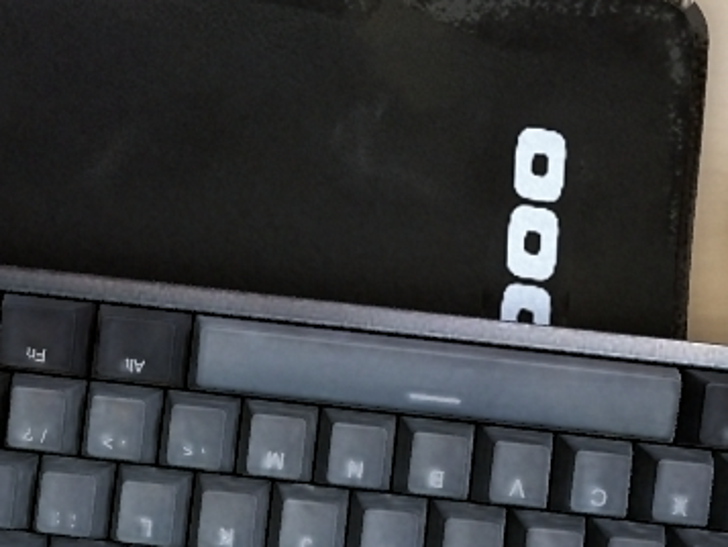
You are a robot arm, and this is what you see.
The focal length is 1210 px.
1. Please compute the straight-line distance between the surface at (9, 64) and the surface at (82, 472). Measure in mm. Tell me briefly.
110 millimeters or so.
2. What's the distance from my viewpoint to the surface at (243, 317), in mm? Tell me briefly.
297 millimeters from the camera.
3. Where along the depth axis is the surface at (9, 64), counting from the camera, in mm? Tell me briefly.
Depth: 311 millimeters.
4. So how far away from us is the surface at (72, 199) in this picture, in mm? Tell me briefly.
Close to 310 millimeters.
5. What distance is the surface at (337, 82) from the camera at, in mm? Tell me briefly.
Looks like 315 millimeters.
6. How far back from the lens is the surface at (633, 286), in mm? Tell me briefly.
It's about 316 millimeters away.
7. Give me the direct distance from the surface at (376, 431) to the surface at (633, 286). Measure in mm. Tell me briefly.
It comes to 81 millimeters.
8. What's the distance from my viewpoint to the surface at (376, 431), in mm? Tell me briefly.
Roughly 283 millimeters.
